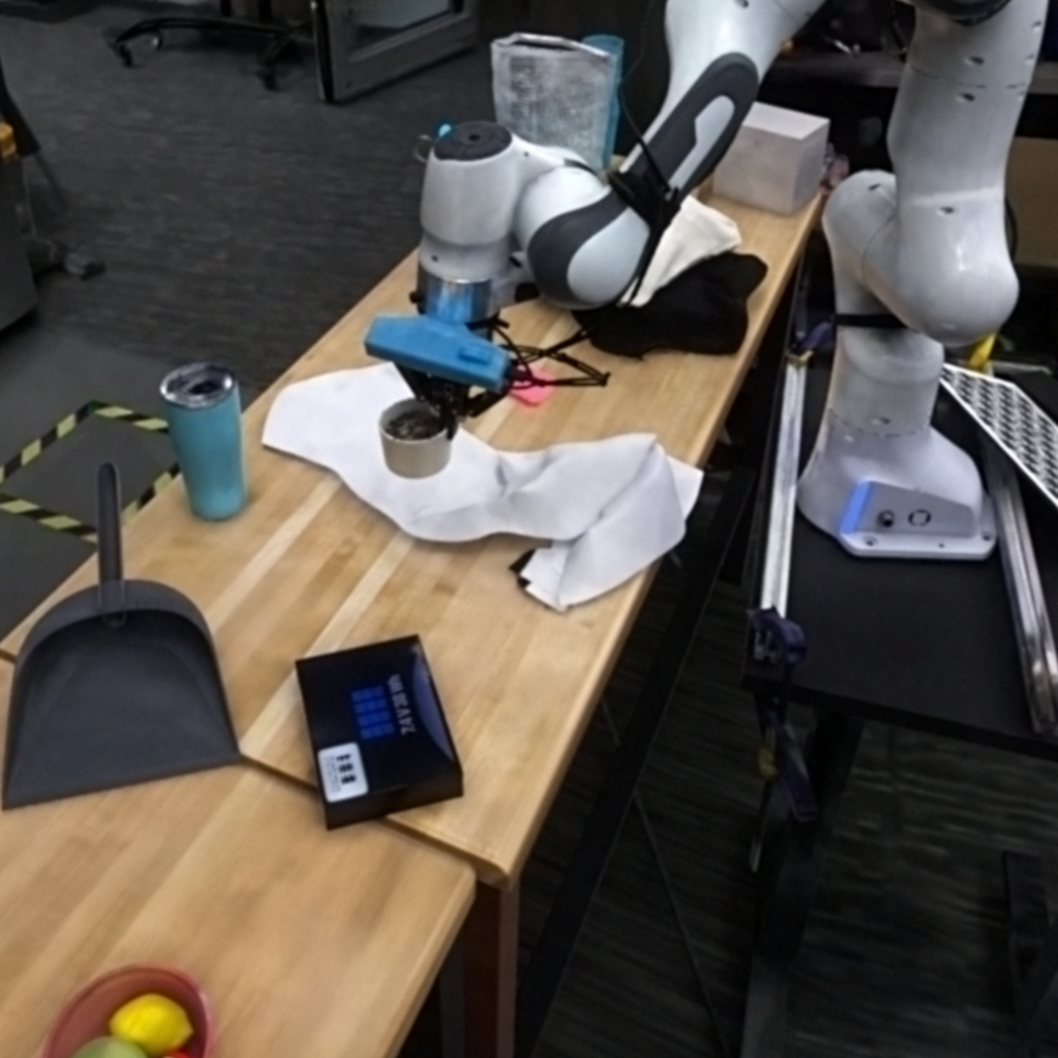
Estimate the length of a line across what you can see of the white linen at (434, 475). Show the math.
Actual size ~ 55.7 cm
Endpoints: (263, 429), (677, 542)
Size in pixels = sqrt((677 - 263)**2 + (542 - 429)**2) = 429 px
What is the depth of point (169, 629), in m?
1.20
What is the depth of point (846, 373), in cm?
120.7
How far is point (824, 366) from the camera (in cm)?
268.0
